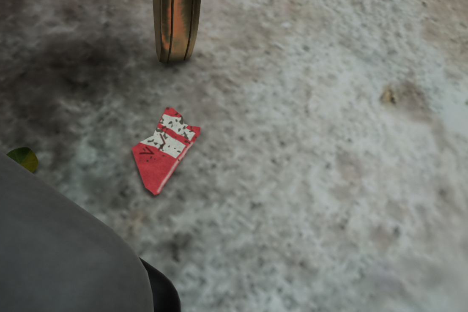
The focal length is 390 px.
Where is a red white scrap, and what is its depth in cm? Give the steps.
Location: (154, 162)
Edges: (145, 139), (179, 162)
Size in the image = √((179 - 145)² + (162 - 139)²) = 41 px
Actual size ≈ 3.9 cm
Depth = focal length × actual size / size in the image = 390 × 3.9 / 41 = 37.1 cm
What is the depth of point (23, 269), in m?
0.124
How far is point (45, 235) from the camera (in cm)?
13.3
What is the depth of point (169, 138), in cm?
36.3
